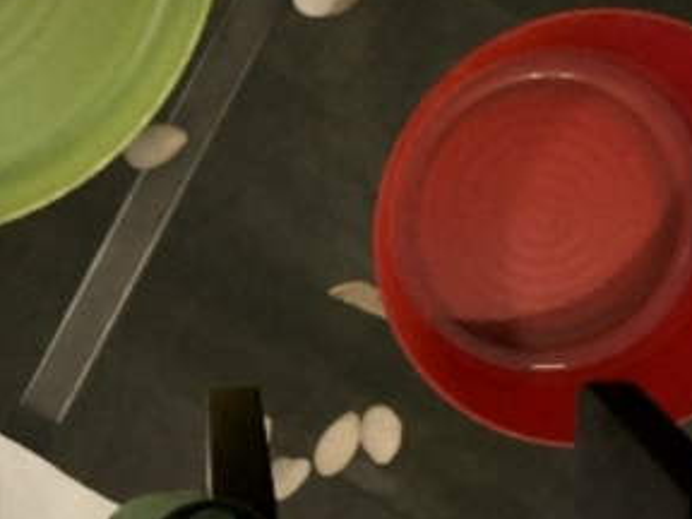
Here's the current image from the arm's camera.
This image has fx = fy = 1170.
the red bowl at pixel (486, 231) z-depth: 14.4 inches
point (438, 344) observed depth: 13.8 inches
estimated 3D distance, point (229, 428) to the red bowl at pixel (486, 231): 9.0 inches
measured distance point (438, 344) to point (359, 291): 1.2 inches
point (229, 428) depth estimate: 5.8 inches
deeper of point (609, 455) and point (359, 291): Point (359, 291)
point (111, 121) depth value: 13.3 inches
estimated 3D distance, point (609, 455) to point (637, 56): 8.3 inches
